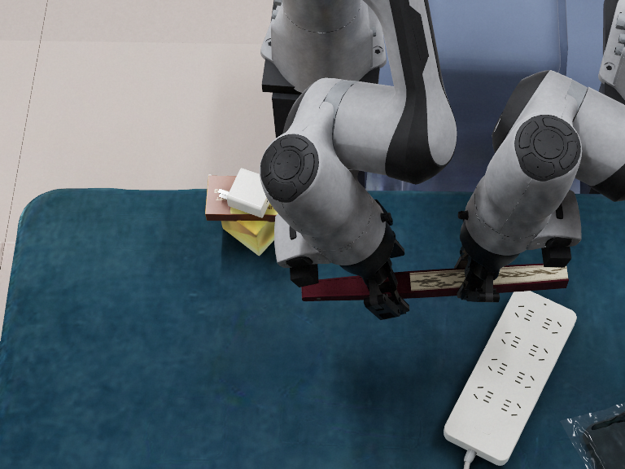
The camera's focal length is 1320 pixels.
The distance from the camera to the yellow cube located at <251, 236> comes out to 5.9 feet.
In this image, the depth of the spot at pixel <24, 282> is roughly 6.0 feet.
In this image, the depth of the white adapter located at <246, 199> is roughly 5.8 feet.
